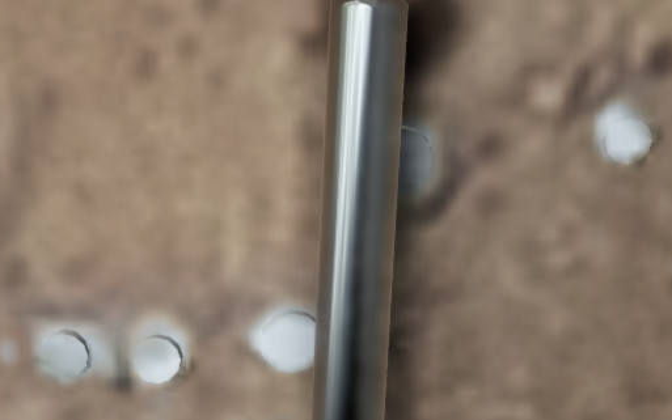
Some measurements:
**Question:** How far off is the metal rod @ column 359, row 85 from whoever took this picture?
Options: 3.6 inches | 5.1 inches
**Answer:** 3.6 inches

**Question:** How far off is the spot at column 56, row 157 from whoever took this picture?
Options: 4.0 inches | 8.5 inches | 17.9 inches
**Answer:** 4.0 inches

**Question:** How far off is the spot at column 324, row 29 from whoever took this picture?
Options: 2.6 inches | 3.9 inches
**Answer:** 3.9 inches

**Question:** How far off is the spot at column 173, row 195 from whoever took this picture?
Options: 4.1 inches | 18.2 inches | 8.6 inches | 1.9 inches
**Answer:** 4.1 inches

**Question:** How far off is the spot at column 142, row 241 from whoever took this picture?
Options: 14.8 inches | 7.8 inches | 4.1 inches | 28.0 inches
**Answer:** 4.1 inches

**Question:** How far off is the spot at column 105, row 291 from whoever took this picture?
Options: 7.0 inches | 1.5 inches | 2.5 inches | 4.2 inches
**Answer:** 4.2 inches

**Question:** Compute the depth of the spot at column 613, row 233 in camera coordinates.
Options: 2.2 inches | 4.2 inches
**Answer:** 4.2 inches

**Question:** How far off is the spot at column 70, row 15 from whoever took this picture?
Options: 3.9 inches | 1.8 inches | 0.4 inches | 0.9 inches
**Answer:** 3.9 inches

